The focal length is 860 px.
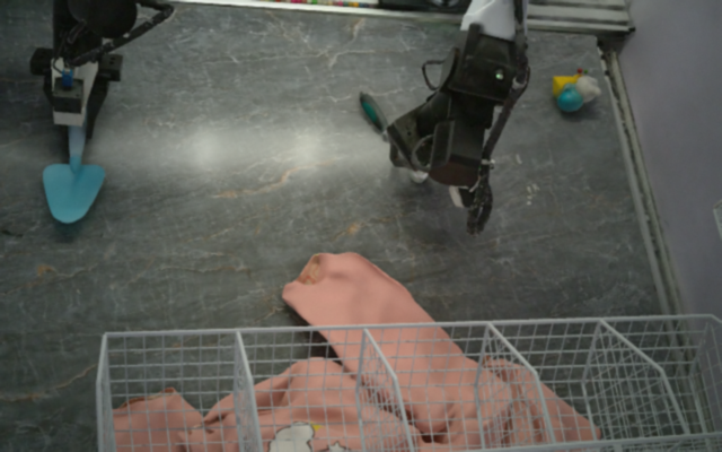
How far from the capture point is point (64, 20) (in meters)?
0.99

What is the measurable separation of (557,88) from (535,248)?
25.6 centimetres

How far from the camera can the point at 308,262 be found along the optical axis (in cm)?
106.1

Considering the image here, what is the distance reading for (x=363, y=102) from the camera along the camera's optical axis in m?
1.18

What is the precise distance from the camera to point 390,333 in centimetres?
102.3

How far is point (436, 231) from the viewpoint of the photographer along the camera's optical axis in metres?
1.14

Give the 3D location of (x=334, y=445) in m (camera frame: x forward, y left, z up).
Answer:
(0.895, 0.028, -0.229)

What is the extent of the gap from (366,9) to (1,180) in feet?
1.86

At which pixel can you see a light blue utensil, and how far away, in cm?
(69, 190), 104.5 cm

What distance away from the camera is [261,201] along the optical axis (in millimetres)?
1104

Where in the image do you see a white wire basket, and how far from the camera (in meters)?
[570,445], 0.581 meters

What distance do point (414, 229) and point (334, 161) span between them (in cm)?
14.2

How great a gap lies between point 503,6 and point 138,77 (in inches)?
20.09

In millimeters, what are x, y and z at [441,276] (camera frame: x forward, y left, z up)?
(1116, -105, -65)

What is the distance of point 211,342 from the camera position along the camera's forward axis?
1013mm

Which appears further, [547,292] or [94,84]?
[547,292]

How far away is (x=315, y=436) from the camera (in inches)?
35.36

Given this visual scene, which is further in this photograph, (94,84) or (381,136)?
(381,136)

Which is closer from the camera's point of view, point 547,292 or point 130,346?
point 130,346
